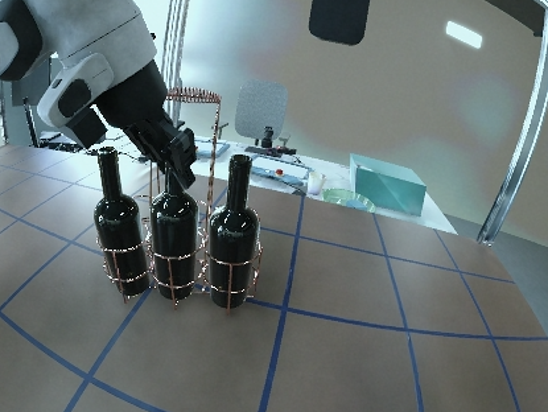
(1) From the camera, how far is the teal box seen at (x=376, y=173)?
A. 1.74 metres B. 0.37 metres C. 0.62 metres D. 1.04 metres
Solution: D. 1.04 metres
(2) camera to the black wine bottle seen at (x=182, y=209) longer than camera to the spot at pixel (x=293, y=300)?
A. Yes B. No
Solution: B. No
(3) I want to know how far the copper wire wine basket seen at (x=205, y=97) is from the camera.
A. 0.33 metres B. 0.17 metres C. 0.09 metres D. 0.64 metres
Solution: A. 0.33 metres
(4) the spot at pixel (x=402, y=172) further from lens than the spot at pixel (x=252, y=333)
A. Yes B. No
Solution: A. Yes
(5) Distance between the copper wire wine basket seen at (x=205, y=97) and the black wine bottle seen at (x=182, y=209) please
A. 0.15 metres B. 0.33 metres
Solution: A. 0.15 metres
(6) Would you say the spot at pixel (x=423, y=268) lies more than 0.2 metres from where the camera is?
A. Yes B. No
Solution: A. Yes
